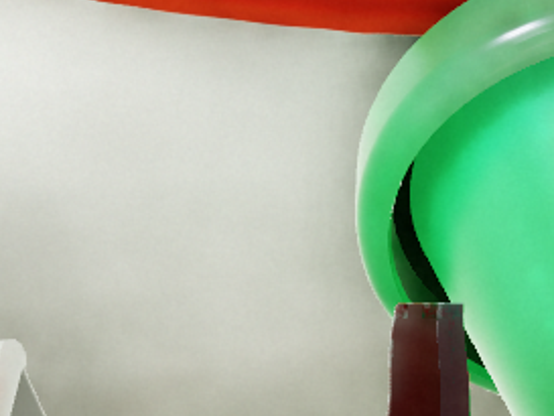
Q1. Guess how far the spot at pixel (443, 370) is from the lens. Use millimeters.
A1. ~149 millimeters

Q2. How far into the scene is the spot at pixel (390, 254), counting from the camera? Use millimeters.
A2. ~204 millimeters

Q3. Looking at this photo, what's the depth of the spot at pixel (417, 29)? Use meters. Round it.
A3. ~0.19 meters

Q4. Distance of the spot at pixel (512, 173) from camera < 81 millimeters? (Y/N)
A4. N

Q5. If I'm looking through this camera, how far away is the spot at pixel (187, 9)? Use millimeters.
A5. ~195 millimeters

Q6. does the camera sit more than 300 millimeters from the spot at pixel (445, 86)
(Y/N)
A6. N

